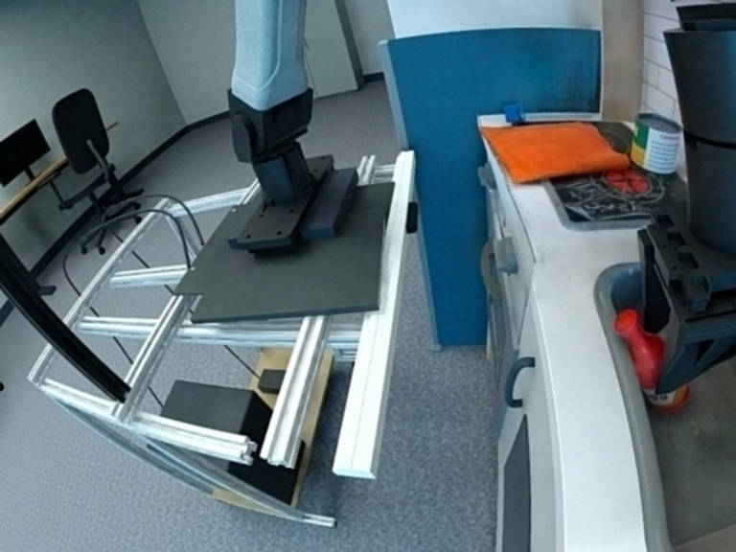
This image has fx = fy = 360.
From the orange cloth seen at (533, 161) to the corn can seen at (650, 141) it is 149 mm.
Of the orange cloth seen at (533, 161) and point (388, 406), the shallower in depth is the orange cloth seen at (533, 161).
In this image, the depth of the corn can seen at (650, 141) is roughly 290 mm.
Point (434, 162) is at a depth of 598 mm.
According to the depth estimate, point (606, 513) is 123 mm from the camera.
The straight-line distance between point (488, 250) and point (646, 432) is 404 mm.
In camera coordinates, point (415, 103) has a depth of 529 mm.
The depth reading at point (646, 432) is 140 mm.
